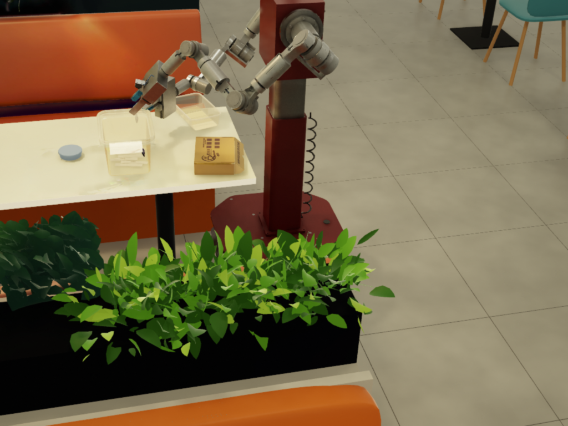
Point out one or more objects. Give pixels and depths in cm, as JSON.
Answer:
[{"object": "brown cardboard box", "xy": [206, 148], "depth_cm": 312.8}, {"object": "blue disc", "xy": [71, 152], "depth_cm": 312.3}, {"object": "plastic storage box lid", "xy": [126, 122], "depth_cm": 307.0}, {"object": "clear tray", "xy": [206, 111], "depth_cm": 345.3}]

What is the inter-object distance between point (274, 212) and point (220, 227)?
254 millimetres

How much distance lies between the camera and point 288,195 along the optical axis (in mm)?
3420

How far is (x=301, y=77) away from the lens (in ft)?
10.066

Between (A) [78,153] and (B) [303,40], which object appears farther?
(A) [78,153]

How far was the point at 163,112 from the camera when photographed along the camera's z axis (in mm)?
3238

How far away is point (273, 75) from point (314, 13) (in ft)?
1.024

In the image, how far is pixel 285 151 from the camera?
330.0 cm

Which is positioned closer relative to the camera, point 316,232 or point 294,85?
point 294,85

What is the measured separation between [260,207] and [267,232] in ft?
0.688

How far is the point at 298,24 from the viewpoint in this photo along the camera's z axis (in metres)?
2.885

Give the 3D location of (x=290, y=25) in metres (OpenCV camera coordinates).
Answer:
(0.022, -0.647, 2.889)

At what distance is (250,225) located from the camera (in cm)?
355.7

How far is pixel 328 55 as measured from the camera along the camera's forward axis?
9.048ft

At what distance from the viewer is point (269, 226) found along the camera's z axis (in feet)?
11.457

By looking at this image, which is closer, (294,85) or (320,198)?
(294,85)

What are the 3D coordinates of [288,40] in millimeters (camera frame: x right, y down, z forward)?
(15, -602, 2924)

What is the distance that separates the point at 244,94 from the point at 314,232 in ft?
3.008
